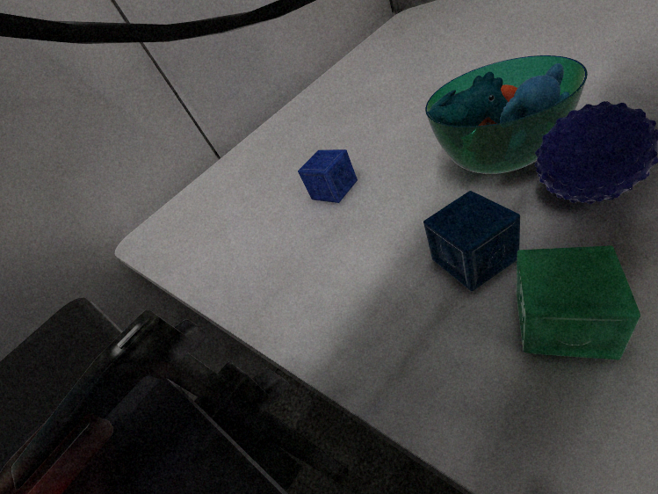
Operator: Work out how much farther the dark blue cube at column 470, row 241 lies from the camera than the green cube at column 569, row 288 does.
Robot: 5.4 cm
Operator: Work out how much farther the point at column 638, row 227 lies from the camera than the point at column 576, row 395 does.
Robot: 6.4 cm
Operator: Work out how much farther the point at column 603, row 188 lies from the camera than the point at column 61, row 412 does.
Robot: 11.0 cm
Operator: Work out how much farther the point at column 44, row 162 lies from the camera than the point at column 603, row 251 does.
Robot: 33.3 cm
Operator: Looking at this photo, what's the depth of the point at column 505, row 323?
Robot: 25.7 cm
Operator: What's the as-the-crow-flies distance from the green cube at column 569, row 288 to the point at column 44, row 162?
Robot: 73.8 cm
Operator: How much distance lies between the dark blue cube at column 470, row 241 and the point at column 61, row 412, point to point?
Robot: 27.8 cm
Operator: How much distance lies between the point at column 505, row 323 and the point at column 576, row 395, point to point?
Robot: 6.2 cm
